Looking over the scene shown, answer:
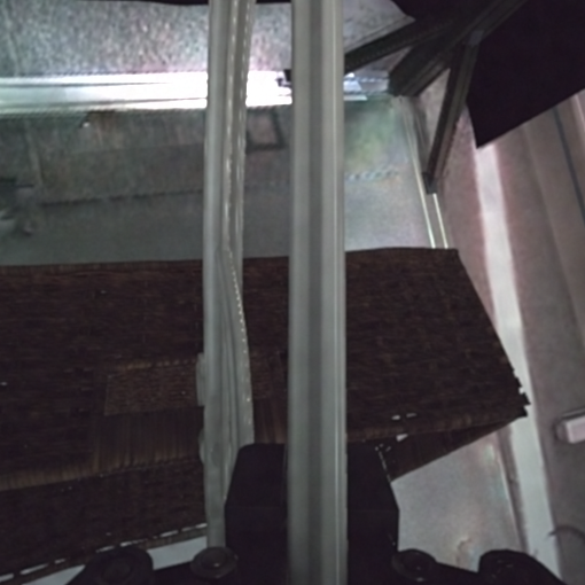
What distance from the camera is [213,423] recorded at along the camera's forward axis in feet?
0.50

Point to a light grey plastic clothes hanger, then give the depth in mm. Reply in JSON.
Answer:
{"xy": [314, 538], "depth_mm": 57}

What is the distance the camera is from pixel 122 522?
419 mm

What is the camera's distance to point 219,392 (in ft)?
0.49

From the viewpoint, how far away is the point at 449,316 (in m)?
0.29

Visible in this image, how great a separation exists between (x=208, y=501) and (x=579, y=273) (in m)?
1.66

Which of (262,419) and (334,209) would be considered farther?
(262,419)

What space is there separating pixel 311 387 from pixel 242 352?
5.9cm

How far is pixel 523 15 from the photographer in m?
1.22

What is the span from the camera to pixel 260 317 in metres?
0.27

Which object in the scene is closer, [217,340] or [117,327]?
[217,340]

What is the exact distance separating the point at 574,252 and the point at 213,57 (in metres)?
1.65

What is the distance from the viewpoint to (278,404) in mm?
231

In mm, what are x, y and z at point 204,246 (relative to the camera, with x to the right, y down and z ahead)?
(-26, -14, 149)

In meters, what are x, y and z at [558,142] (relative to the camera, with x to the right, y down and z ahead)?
(0.834, -0.470, 1.572)

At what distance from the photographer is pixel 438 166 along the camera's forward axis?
4.351 feet

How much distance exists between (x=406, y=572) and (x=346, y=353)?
0.21m
